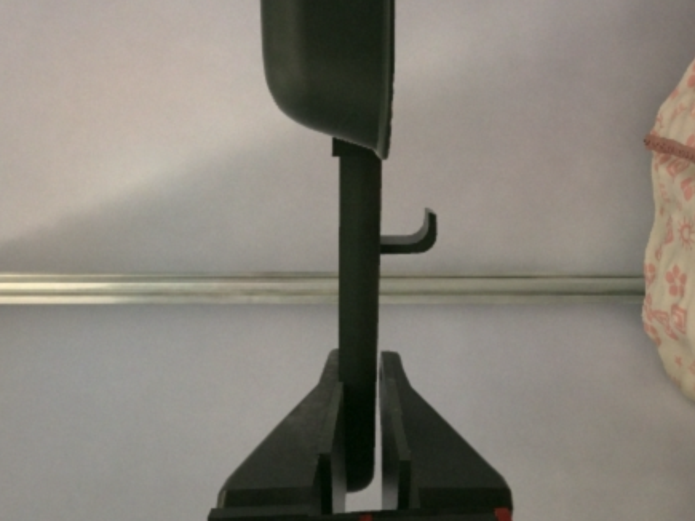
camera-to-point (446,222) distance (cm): 61
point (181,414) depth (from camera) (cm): 48
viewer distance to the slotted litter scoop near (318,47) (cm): 10
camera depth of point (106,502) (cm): 40
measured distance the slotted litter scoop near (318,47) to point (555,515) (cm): 39
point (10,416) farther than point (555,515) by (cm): 10
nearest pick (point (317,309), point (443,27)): point (443,27)
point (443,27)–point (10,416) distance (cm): 54
